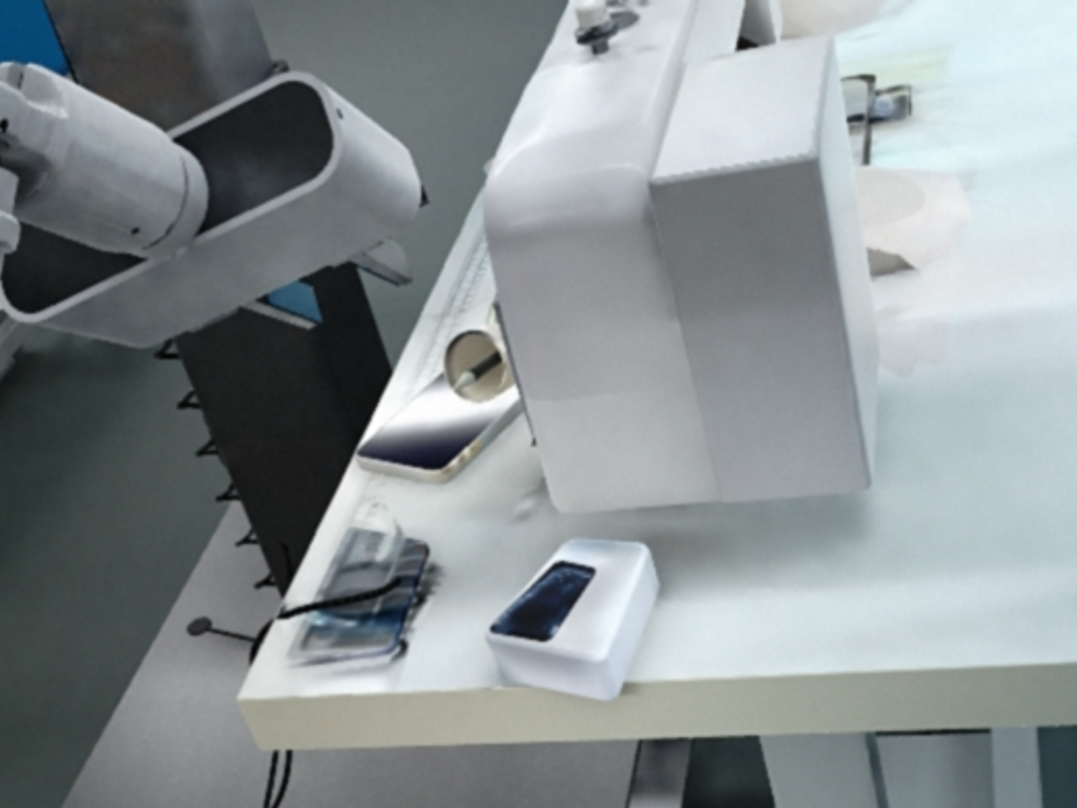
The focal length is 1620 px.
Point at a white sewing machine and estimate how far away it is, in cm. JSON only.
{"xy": [621, 227], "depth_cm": 74.4}
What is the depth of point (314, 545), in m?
0.94
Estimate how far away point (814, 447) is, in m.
0.78
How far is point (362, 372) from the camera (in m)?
1.47
